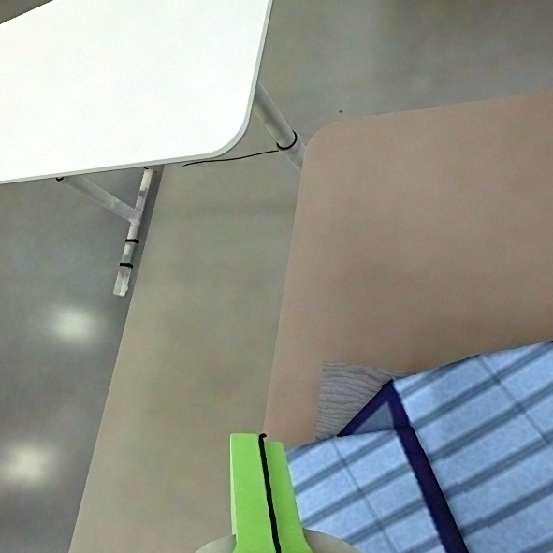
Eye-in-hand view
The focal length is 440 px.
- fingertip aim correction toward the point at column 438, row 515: right 160 mm, down 169 mm
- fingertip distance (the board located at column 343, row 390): 332 mm
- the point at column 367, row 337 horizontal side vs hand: right
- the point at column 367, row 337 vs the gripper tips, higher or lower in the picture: higher
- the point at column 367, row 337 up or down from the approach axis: down
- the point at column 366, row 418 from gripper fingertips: 322 mm
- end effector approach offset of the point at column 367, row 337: 394 mm
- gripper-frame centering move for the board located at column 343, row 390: right 106 mm, down 102 mm
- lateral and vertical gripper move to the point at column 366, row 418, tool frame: right 120 mm, down 118 mm
